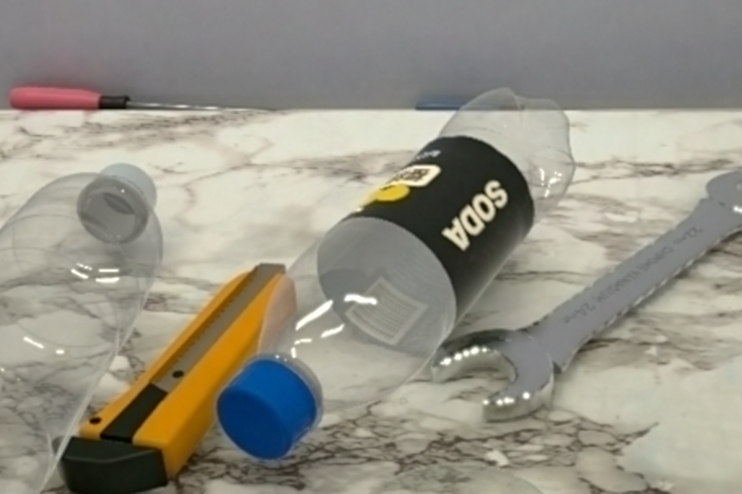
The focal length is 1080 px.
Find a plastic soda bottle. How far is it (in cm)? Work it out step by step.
Location: (441, 233)
Edge pixels: (364, 201), (471, 305)
Apparent size = sqrt((471 - 364)**2 + (305 - 201)**2) = 149 px
Physical size ~ 5.7 cm
Depth = focal length * physical size / apparent size = 1080 * 5.7 / 149 = 41.3 cm
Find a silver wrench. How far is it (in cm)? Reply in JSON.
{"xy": [537, 343], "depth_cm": 41.0}
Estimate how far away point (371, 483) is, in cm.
36.5
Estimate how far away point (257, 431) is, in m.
0.348
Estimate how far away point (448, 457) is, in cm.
37.3
